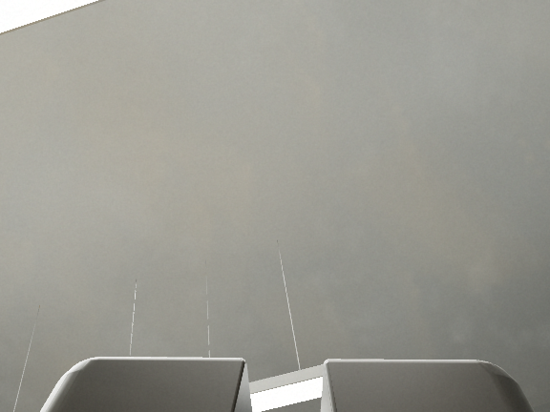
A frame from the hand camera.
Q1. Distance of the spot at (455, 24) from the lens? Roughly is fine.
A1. Roughly 72 in.

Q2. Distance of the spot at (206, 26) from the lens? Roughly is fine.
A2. Roughly 67 in.

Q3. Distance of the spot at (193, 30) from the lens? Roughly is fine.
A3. Roughly 67 in.

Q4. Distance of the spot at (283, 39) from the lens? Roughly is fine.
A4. Roughly 70 in.

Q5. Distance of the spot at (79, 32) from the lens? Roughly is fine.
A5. Roughly 66 in.

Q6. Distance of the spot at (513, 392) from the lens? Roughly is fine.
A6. Roughly 2 in.

